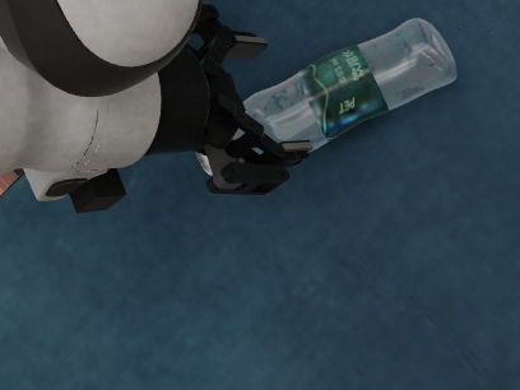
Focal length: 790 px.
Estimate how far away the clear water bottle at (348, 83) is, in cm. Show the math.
Actual size: about 6.2 cm
Opposite edges: (333, 52), (366, 119)
Size in the image = sqrt((366 - 333)^2 + (119 - 52)^2) = 75 px
Depth = focal length * actual size / size in the image = 790 * 6.2 / 75 = 65.3 cm
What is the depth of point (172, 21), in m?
0.339
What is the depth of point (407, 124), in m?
0.690
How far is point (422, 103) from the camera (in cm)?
69.0
